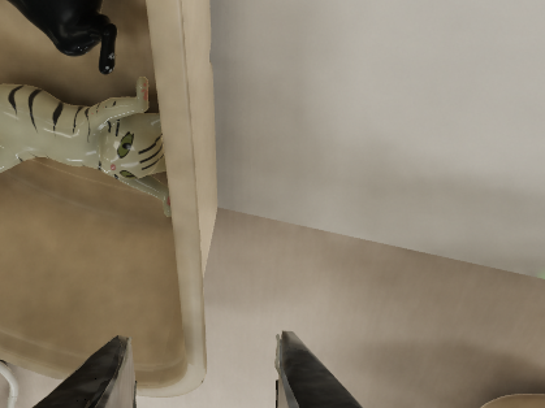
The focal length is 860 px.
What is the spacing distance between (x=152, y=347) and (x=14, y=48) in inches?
3.32

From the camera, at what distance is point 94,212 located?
0.254 metres

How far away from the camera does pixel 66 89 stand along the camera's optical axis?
0.707ft

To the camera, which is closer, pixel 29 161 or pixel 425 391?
pixel 29 161

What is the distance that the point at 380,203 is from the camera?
0.211 meters

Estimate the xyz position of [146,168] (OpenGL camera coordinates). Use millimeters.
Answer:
(-31, 9, -207)

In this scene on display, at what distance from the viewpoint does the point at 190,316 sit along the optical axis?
0.604 ft

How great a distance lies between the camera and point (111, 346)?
132mm

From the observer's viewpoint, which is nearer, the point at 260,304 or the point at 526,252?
the point at 526,252

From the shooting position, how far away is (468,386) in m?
0.266

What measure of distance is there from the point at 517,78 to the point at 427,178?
37 mm

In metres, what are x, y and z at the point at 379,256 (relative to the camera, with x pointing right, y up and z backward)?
(0.029, -0.014, -0.232)

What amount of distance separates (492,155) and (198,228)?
69 mm

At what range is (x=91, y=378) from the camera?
0.394ft

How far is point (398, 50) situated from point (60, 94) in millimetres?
91

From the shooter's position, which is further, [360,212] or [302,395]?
[360,212]

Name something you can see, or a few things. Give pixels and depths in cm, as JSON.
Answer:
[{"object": "striped cat doll", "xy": [43, 124], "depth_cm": 20.6}]

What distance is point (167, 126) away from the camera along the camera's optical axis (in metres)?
0.138
